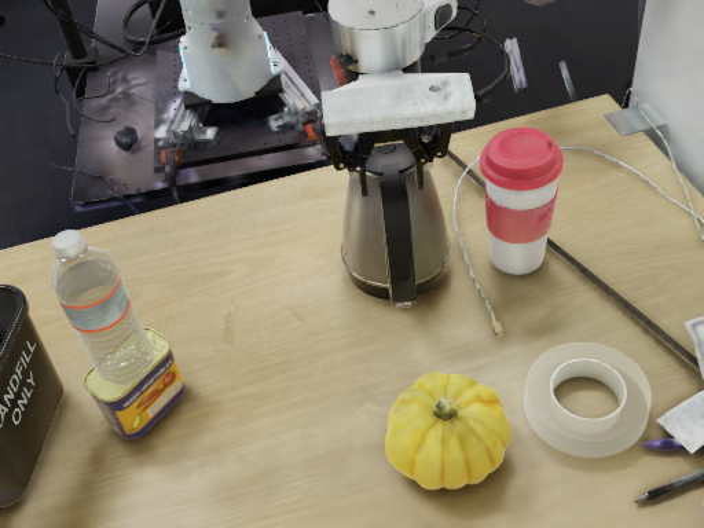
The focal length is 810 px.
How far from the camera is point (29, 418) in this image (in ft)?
2.882

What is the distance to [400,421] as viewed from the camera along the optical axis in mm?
829

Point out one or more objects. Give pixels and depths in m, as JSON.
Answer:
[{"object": "red cup lid", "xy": [508, 162], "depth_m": 0.916}, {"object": "clear water bottle", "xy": [112, 326], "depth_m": 0.805}, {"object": "yellow fruit", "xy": [437, 448], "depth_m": 0.801}, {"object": "purple pen", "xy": [666, 443], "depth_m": 0.840}, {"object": "clear tape roll", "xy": [623, 433], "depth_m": 0.831}]

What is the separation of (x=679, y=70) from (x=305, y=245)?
57.8 centimetres

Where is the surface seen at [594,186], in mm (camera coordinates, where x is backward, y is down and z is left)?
(-1138, -109, -340)

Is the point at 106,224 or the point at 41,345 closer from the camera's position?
the point at 41,345

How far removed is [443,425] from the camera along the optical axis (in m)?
0.818

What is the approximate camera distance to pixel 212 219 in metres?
1.169

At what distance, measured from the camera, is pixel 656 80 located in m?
1.208

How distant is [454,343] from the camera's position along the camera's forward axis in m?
0.971

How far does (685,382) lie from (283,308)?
48.2 centimetres

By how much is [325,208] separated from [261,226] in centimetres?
9.4

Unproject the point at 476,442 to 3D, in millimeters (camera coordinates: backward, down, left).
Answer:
(-803, 176, -123)

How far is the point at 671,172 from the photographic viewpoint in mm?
1142

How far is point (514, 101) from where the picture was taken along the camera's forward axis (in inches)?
105.16

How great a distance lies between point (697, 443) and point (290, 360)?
45.6 centimetres

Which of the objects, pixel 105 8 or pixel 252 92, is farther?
pixel 105 8

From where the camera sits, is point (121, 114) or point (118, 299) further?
point (121, 114)
